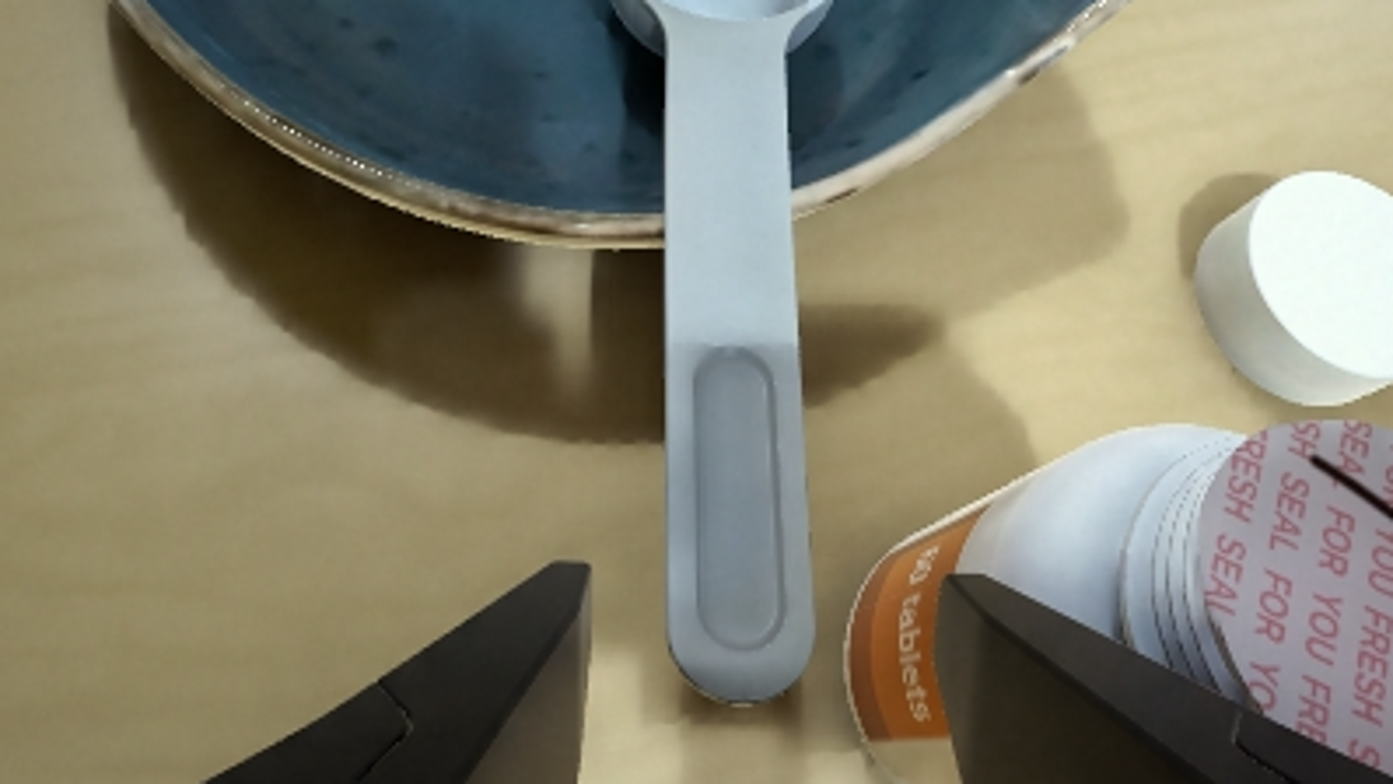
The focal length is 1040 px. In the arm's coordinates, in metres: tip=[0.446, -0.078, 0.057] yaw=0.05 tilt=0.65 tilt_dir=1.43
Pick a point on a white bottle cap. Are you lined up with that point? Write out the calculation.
White bottle cap: pixel (1310, 320)
Spot straight below the gripper: (721, 637)
Error right in the image ≈ 0.116 m
Error up in the image ≈ 0.065 m
Image right, in the arm's axes = (cos(yaw), sin(yaw)) = (cos(0.05), sin(0.05)) = (0.999, 0.050)
Image up, in the arm's axes = (-sin(yaw), cos(yaw)) = (-0.050, 0.999)
Move = error right × image right + error up × image up = 0.116 × (0.999, 0.050) + 0.065 × (-0.050, 0.999) = (0.113, 0.071) m
Goal = tip + move = (0.446, -0.078) + (0.113, 0.071) = (0.559, -0.007) m
Length of the move = √(0.113² + 0.071²) = 0.133 m
Lined up (within 0.02 m)? 0.133 ≥ 0.02, so no
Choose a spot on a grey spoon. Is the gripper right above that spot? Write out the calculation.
Grey spoon: pixel (740, 561)
Spot straight below the gripper: (721, 637)
Error right in the image ≈ 0.002 m
Error up in the image ≈ 0.010 m
Image right, in the arm's axes = (cos(yaw), sin(yaw)) = (cos(0.05), sin(0.05)) = (0.999, 0.050)
Image up, in the arm's axes = (-sin(yaw), cos(yaw)) = (-0.050, 0.999)
Move = error right × image right + error up × image up = 0.002 × (0.999, 0.050) + 0.010 × (-0.050, 0.999) = (0.001, 0.010) m
Goal = tip + move = (0.446, -0.078) + (0.001, 0.010) = (0.447, -0.068) m
Length of the move = √(0.001² + 0.010²) = 0.010 m
Lined up (within 0.02 m)? 0.010 < 0.02, so yes
